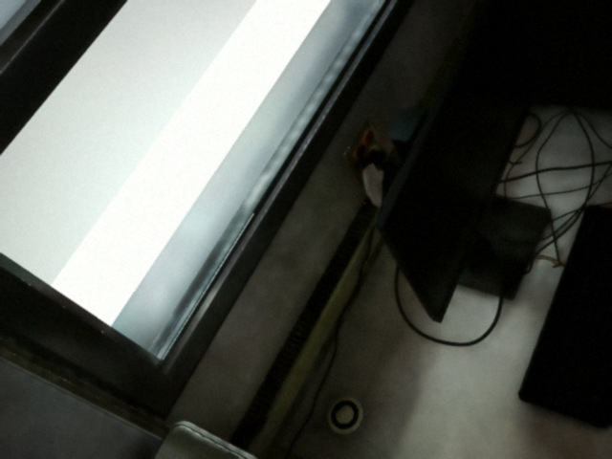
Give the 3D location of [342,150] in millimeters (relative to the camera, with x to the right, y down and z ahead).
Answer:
(79, -169, 1346)

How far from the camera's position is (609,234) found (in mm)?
1279

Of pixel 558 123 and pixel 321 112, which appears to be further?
pixel 558 123

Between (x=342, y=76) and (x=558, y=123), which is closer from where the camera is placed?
(x=342, y=76)

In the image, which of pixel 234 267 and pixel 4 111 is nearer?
pixel 4 111

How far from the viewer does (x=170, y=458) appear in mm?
852

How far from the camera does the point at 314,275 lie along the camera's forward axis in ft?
4.482

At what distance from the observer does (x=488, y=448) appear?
3.838 ft

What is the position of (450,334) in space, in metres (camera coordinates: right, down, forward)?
(0.306, 0.221, 1.325)

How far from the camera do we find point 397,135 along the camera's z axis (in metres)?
1.145

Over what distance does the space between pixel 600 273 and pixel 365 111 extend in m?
0.587

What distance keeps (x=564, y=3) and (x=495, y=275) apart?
1.898ft

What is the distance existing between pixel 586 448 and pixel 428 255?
17.65 inches

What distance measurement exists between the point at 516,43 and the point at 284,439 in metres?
0.933

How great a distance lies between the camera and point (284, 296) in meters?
1.296

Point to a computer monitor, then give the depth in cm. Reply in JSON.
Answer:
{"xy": [454, 189], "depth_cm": 109.2}

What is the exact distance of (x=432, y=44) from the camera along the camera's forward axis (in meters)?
1.558

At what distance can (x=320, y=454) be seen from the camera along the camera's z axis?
4.240 ft
